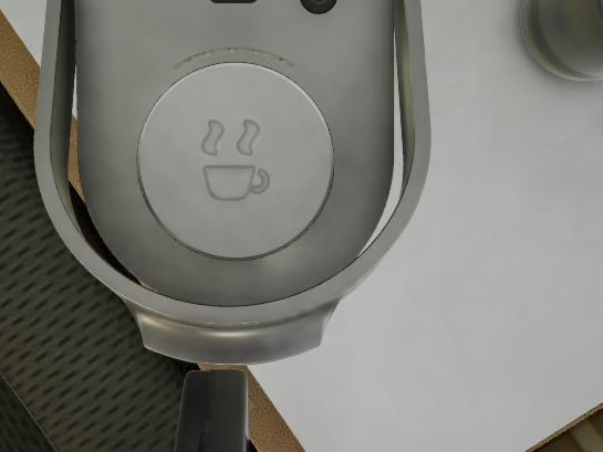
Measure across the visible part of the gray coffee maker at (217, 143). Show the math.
Physical size ≈ 11.1 cm
Opposite edges: (34, 143), (431, 143)
Apparent size = 431 - 34 = 397 px
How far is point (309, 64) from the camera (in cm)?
22.1
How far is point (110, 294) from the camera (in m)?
0.61
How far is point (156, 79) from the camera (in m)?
0.22
